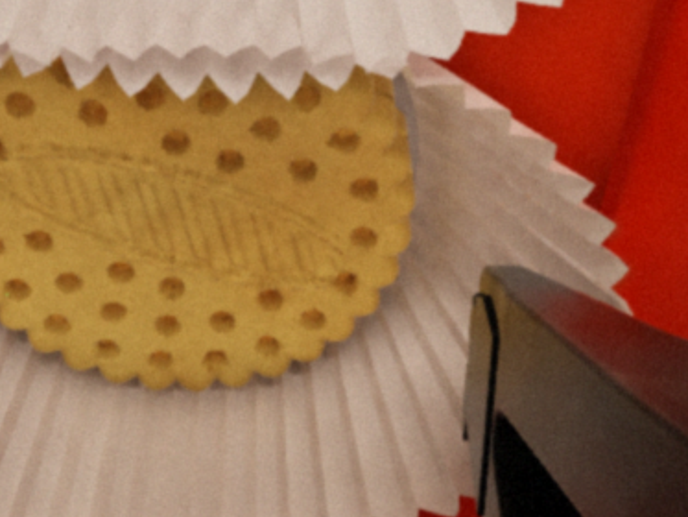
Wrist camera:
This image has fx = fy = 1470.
closer to camera (the surface at (384, 19) vs the surface at (563, 115)): The surface at (384, 19)
the surface at (563, 115) to the surface at (473, 228) dist: 17 mm
range to the surface at (428, 493): 149 mm
the surface at (605, 74) depth from viewpoint: 156 mm
distance between the surface at (605, 74) and the surface at (198, 360): 54 mm
the surface at (37, 412) distance from the surface at (428, 493): 44 mm
